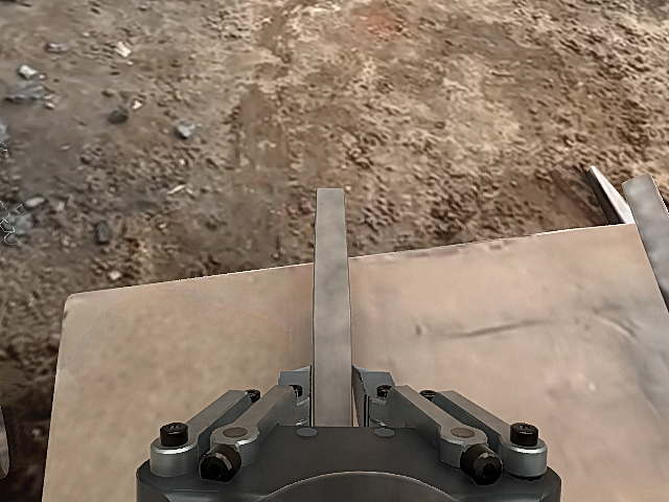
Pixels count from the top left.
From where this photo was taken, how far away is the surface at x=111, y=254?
Looks like 0.445 m.

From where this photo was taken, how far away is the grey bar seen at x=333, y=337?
Looks like 0.228 m.

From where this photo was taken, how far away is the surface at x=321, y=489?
Looks like 0.088 m.

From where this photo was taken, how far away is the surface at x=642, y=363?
Looks like 0.262 m.

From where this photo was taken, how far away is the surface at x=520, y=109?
Looks like 0.577 m.

